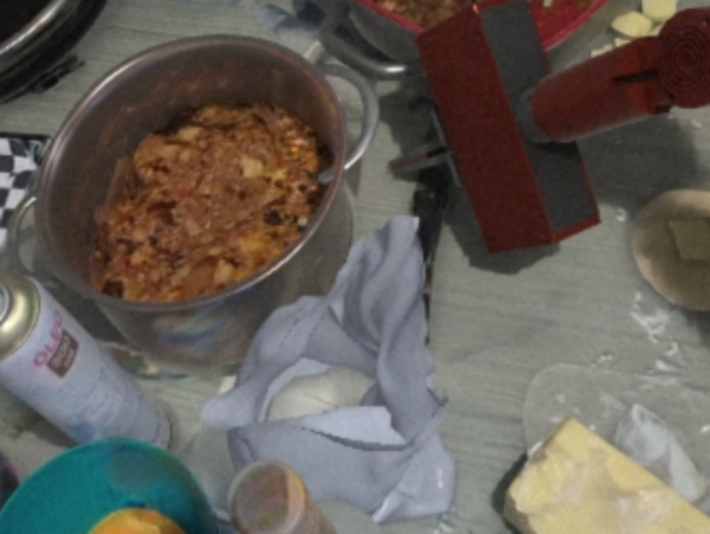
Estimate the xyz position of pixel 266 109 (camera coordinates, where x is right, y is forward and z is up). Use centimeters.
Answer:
(-7.2, 77.2, 12.7)

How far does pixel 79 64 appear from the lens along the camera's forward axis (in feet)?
3.024

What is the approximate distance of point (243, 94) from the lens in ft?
2.568

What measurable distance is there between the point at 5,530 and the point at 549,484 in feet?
1.178

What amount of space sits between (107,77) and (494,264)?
33.4 centimetres

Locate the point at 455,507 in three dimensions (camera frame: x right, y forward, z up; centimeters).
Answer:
(6.9, 66.2, -16.6)

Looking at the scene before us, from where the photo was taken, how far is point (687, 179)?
2.481 feet

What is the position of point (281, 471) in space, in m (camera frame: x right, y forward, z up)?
(-0.028, 0.355, -0.077)

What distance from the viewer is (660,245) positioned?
727mm

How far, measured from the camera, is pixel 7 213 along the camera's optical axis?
0.850m

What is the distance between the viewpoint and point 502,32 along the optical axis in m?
0.631

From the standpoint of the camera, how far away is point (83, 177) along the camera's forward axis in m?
0.755

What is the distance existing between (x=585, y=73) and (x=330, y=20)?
0.265m

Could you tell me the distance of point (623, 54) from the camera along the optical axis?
545mm

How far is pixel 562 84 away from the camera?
0.587m

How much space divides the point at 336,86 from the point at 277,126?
0.372ft
